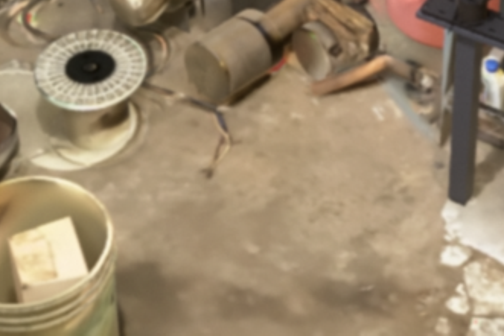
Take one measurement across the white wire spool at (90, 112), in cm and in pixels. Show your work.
Real size ≈ 30.5 cm
Opposite edges: (88, 30), (92, 167)
Size in the image = sqrt((92 - 88)^2 + (167 - 30)^2) = 137 px
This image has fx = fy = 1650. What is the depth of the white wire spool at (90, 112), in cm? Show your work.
Distance = focal length * real size / size in the image = 1650 * 30.5 / 137 = 367.3 cm
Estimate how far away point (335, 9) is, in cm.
387.9
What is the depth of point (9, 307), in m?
2.885
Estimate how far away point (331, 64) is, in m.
3.824
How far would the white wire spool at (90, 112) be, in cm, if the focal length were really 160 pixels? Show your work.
Distance = focal length * real size / size in the image = 160 * 30.5 / 137 = 35.6 cm
